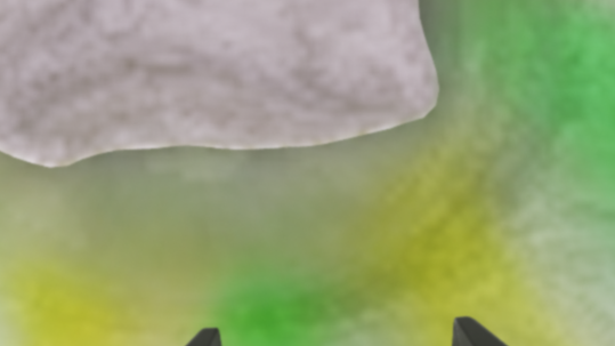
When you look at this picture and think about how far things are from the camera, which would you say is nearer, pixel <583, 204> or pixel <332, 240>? Pixel <583, 204>
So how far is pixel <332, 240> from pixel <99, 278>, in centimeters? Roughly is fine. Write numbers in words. Thirteen centimetres
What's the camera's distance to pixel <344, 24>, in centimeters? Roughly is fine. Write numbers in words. Twenty-four centimetres
